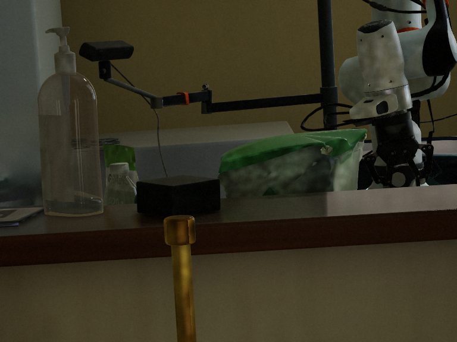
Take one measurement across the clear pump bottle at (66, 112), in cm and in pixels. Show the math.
True span: about 27.2 cm
Edge pixels: (61, 27), (73, 216)
Apparent span = sqrt((73 - 61)^2 + (216 - 27)^2) = 189 px
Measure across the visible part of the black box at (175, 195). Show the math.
True span: about 12.3 cm
Edge pixels: (134, 199), (220, 192)
Apparent span = sqrt((220 - 134)^2 + (199 - 192)^2) = 86 px
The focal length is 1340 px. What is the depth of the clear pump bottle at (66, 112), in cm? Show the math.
Depth = focal length * true span / apparent span = 1340 * 27.2 / 189 = 192.8 cm
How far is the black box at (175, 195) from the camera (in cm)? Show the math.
Depth = focal length * true span / apparent span = 1340 * 12.3 / 86 = 191.7 cm
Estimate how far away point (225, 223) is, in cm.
176.1
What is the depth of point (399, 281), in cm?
182.6
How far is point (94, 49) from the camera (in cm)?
267.8
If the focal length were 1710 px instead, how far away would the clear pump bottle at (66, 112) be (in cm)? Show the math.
Depth = focal length * true span / apparent span = 1710 * 27.2 / 189 = 246.1 cm
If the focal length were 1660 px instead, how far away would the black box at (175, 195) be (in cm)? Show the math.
Depth = focal length * true span / apparent span = 1660 * 12.3 / 86 = 237.4 cm
